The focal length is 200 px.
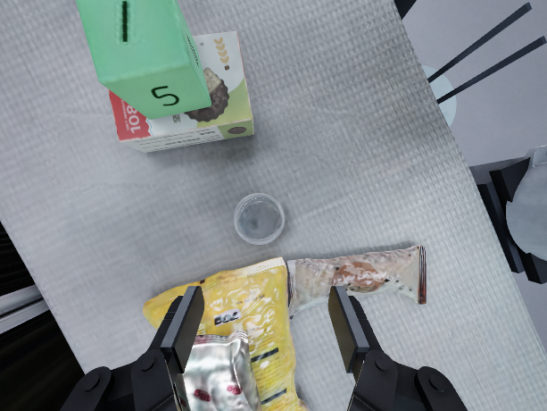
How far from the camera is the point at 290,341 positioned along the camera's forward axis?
0.812 feet

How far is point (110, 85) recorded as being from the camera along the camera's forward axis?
15.6 centimetres

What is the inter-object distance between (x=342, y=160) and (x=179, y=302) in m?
0.254

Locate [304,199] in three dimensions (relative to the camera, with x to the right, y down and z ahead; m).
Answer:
(0.043, -0.008, 0.280)

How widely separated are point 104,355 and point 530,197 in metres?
0.601

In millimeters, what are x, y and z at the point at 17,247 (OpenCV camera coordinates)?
(-341, 57, 260)

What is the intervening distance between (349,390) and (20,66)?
624 mm

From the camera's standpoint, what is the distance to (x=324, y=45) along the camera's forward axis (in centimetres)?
28.0

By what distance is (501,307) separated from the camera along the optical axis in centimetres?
29.5

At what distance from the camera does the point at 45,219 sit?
26.2 cm

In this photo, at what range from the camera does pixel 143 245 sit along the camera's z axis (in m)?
0.268

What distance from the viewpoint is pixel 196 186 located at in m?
0.272

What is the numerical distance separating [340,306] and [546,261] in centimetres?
38.5

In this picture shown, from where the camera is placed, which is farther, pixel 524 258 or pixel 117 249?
pixel 524 258

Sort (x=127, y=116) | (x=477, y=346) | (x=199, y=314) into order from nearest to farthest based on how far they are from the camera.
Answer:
(x=199, y=314) → (x=127, y=116) → (x=477, y=346)

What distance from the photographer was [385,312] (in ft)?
0.939
